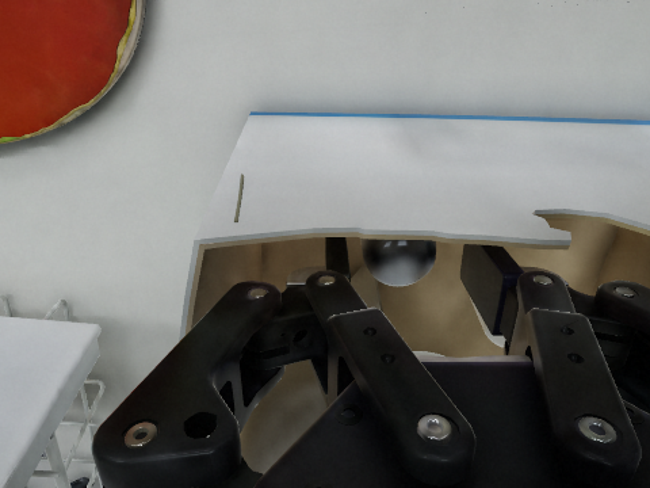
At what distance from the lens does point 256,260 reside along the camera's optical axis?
0.247 metres

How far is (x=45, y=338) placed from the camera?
0.750ft

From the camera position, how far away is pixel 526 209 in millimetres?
135

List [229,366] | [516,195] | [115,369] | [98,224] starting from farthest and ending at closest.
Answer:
[115,369], [98,224], [516,195], [229,366]

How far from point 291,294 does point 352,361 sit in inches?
1.61

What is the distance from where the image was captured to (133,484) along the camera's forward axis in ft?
0.237

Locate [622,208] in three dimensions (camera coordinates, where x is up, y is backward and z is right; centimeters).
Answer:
(1.1, -13.7, 8.9)

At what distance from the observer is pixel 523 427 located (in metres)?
0.080

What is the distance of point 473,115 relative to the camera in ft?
0.727

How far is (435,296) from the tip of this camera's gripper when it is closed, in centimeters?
11.6

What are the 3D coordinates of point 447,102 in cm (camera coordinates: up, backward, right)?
(6.8, -22.0, 5.9)

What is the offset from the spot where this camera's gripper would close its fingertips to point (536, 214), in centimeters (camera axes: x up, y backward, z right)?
(1.1, 3.4, 3.4)

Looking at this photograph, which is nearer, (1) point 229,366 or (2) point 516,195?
(1) point 229,366

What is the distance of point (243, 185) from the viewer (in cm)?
14.4

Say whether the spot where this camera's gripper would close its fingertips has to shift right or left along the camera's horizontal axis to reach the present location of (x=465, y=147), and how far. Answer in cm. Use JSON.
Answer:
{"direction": "right", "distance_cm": 2.7}

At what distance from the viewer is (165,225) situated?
0.250 metres

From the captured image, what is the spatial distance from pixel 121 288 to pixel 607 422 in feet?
0.855

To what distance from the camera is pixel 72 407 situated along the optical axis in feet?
1.066

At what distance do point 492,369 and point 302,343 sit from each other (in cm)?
5.0

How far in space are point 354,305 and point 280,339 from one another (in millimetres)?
23

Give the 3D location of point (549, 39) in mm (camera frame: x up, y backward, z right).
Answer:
(92, -206, 102)

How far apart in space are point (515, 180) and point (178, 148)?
0.524ft

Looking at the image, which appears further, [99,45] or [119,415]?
[99,45]

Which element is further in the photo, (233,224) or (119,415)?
(233,224)

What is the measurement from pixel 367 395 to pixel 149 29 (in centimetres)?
19.0

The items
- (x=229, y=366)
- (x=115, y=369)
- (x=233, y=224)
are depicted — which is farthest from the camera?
(x=115, y=369)

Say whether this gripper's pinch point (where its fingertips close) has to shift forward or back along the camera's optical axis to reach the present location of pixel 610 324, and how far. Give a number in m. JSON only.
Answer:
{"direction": "back", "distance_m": 0.054}
